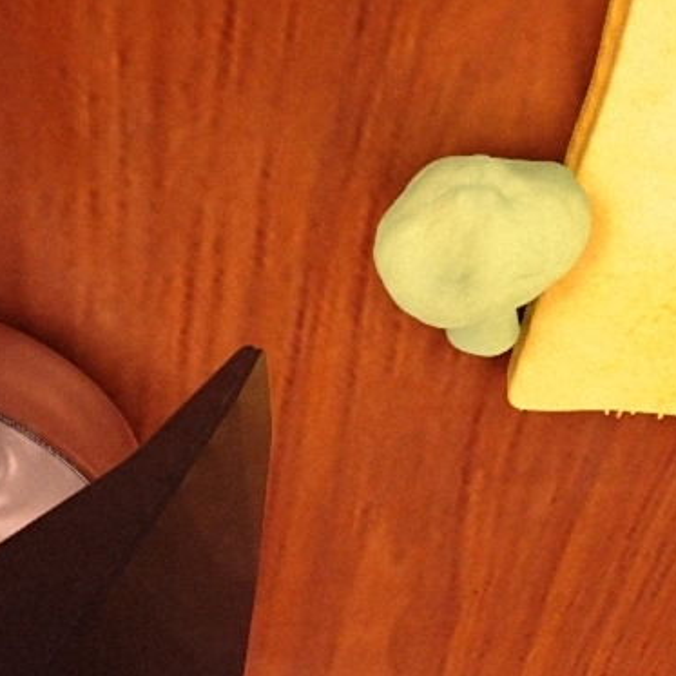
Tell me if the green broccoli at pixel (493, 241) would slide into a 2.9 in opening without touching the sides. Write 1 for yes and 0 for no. 1
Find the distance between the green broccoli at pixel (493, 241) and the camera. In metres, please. About 0.156 m from the camera.
